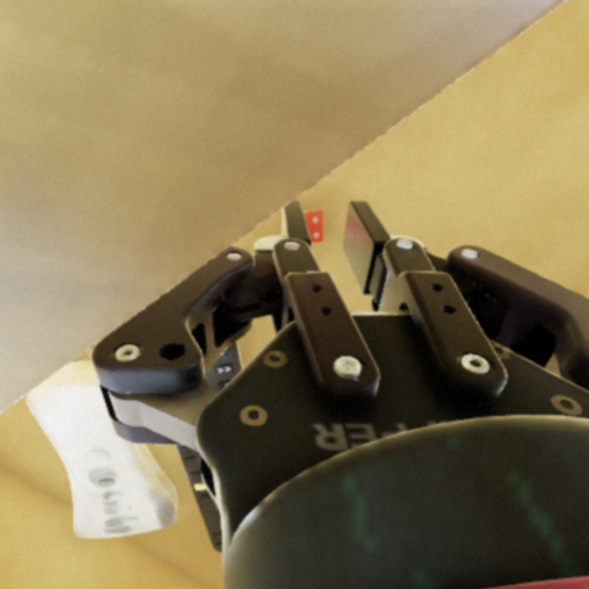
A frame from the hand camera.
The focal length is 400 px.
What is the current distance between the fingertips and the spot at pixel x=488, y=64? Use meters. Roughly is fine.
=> 0.10 meters.
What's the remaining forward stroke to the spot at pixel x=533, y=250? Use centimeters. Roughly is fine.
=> 3 centimeters.
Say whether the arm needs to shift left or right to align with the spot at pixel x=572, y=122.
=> Right.
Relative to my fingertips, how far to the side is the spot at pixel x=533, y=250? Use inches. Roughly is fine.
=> Right by 5 inches.
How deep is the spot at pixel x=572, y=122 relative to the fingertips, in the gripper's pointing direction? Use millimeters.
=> 42 millimeters.
